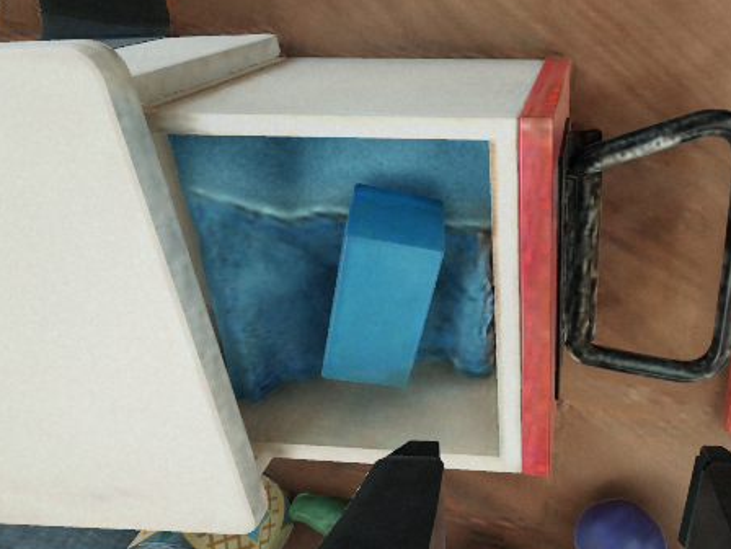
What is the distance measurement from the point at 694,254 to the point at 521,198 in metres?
0.117

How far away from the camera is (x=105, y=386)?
0.206 metres

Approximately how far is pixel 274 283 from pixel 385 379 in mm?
51

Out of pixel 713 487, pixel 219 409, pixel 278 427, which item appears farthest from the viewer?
pixel 278 427

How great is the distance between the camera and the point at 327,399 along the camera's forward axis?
0.238m

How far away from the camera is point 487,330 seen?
0.757ft

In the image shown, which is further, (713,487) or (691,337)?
(691,337)

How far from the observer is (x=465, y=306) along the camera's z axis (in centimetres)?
22.1

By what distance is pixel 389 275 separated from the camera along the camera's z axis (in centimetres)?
18.9

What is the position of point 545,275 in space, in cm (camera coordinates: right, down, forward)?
(4.9, 0.0, 16.2)

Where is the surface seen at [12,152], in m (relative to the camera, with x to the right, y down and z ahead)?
(-0.078, -0.029, 0.176)

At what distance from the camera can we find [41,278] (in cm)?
19.3

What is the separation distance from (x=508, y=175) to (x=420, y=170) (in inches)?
1.97

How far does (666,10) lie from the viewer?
194 mm

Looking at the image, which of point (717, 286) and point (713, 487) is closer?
point (713, 487)

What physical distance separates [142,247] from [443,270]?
0.092 meters

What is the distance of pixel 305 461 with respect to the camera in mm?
351
